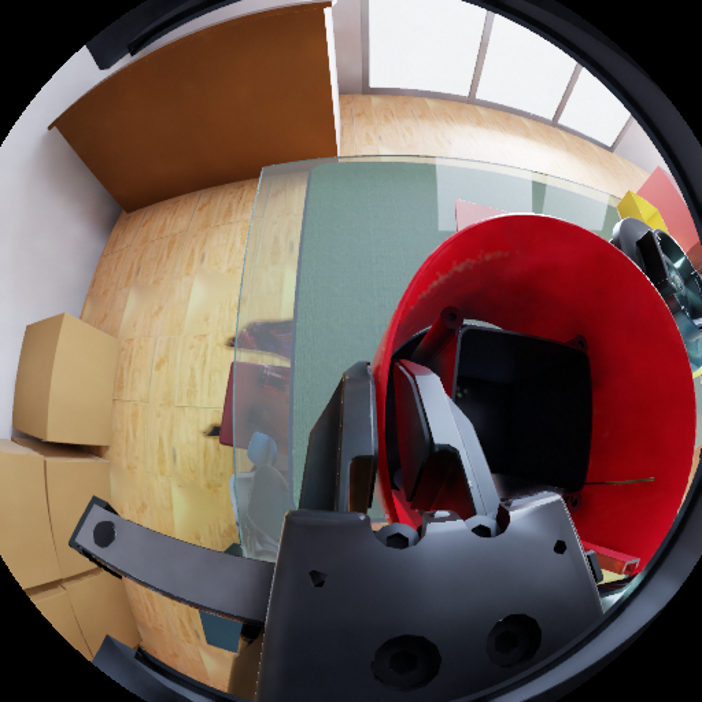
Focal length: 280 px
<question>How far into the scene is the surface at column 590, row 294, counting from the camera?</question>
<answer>approx. 0.131 m</answer>
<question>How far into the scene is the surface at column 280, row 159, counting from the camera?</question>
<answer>approx. 1.206 m</answer>
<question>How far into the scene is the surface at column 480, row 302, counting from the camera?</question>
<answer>approx. 0.211 m</answer>
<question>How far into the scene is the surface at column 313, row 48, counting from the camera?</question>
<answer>approx. 0.625 m</answer>
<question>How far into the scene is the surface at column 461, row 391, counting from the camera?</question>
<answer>approx. 0.247 m</answer>
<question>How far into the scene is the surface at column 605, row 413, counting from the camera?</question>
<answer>approx. 0.148 m</answer>
